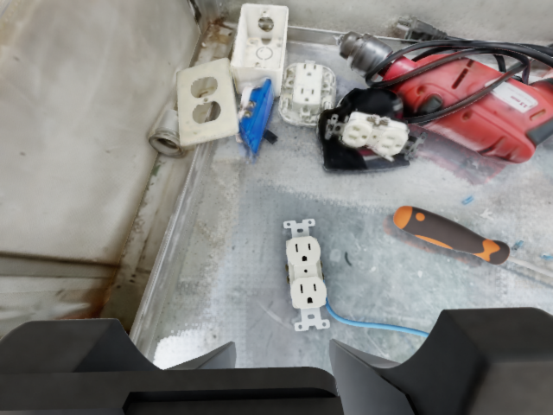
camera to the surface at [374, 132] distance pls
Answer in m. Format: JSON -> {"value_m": 0.292}
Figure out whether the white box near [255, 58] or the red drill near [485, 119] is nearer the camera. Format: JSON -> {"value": "red drill"}
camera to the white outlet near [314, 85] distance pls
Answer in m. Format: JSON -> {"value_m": 0.327}
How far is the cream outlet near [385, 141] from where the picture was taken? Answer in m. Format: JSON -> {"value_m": 0.296}
